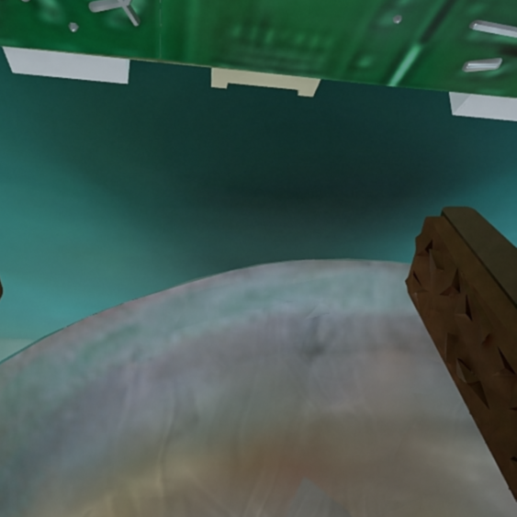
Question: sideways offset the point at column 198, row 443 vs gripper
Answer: Left by 3 mm.

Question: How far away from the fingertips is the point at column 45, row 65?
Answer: 37 mm.

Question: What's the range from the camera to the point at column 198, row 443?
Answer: 125 mm.

